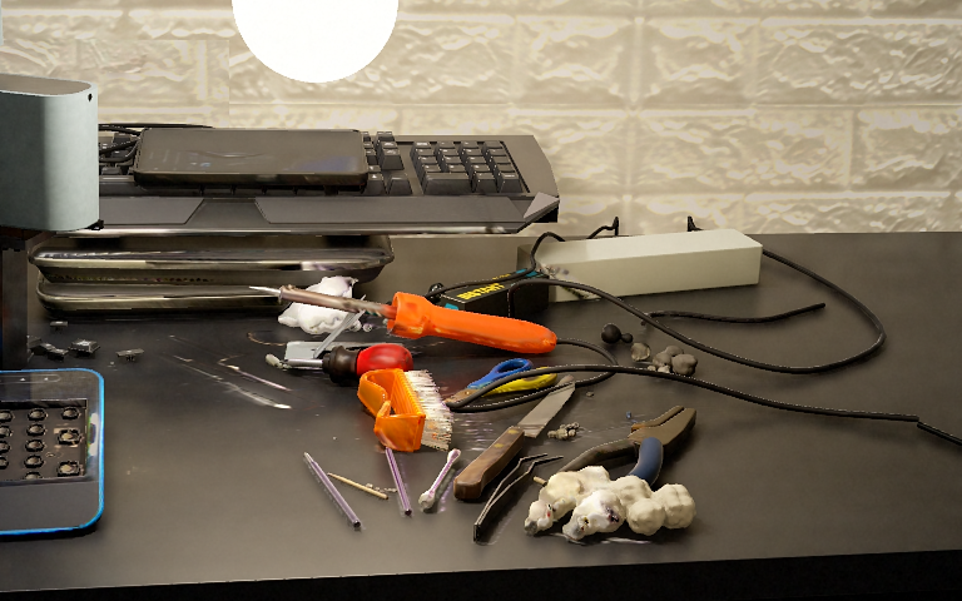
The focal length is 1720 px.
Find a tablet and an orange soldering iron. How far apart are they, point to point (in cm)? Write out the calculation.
Tablet: pixel (308, 168), depth ≈ 124.7 cm
Orange soldering iron: pixel (514, 333), depth ≈ 117.3 cm
Gap in the image plane ≈ 18.9 cm
Depth gap = 124.7 − 117.3 = 7.4 cm
Straight-line distance = √(gap in the image plane² + depth gap²) = √(18.9² + 7.4²) = 20.3 cm
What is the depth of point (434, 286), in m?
1.28
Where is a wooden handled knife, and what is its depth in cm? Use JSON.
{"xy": [504, 445], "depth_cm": 101.1}
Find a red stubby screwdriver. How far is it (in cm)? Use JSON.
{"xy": [342, 359], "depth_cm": 111.1}
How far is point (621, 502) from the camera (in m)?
0.94
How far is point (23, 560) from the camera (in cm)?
88.0
